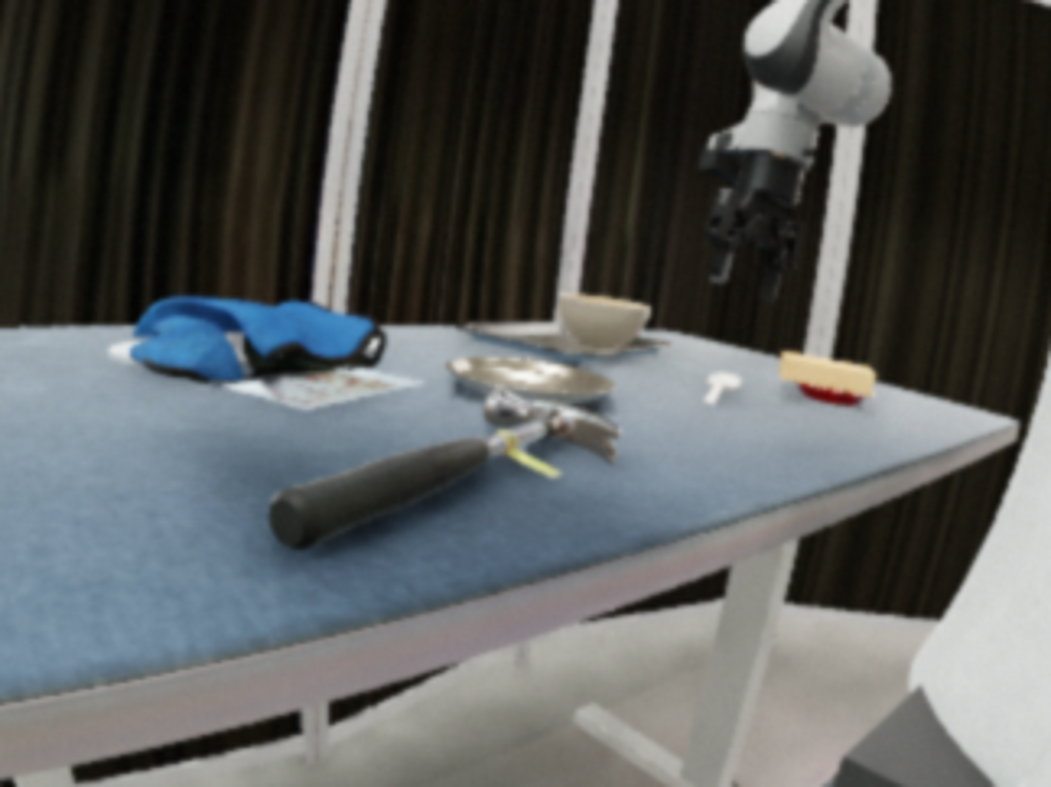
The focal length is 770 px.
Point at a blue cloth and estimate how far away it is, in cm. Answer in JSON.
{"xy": [190, 323], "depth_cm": 55.6}
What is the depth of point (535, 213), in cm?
127.3
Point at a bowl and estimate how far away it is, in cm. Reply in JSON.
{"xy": [613, 333], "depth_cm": 93.2}
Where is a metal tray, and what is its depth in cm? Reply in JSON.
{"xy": [561, 352], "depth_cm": 79.3}
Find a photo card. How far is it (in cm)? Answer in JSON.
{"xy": [284, 385], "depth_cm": 52.9}
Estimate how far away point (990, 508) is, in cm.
171.4
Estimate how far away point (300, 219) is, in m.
0.921
